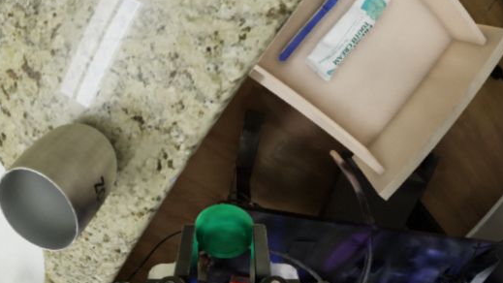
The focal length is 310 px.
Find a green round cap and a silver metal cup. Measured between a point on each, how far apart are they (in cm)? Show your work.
Green round cap: at (215, 223), depth ≈ 15.2 cm
Silver metal cup: at (51, 172), depth ≈ 19.4 cm
Difference in the image plane ≈ 12.2 cm
Depth difference = 19.4 - 15.2 = 4.2 cm
Straight-line distance = √(difference in the image plane² + depth difference²) = √(12.2² + 4.2²) = 12.9 cm
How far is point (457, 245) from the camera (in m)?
0.514
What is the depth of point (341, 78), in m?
0.392
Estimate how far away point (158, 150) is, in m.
0.298
